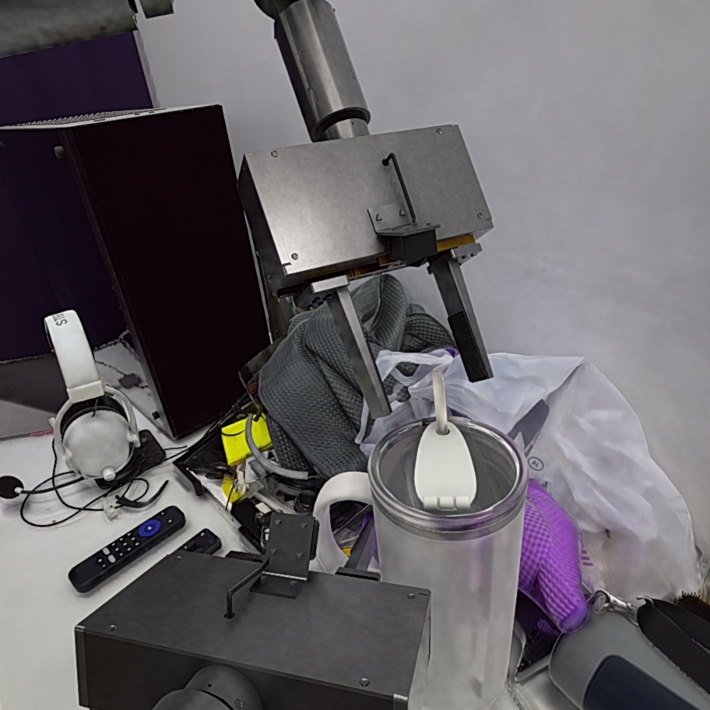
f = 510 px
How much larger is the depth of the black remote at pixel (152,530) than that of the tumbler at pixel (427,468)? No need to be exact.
Just about 12 inches.

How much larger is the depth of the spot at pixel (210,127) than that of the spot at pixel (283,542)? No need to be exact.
Just about 16 inches.

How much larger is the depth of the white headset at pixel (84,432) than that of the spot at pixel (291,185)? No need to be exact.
Just about 13 inches.

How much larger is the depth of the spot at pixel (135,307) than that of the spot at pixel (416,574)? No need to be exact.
Just about 15 inches.

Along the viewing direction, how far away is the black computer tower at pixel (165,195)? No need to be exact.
The camera is 27 inches from the black computer tower at pixel (165,195).

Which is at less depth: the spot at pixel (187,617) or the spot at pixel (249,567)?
The spot at pixel (187,617) is nearer the lens.

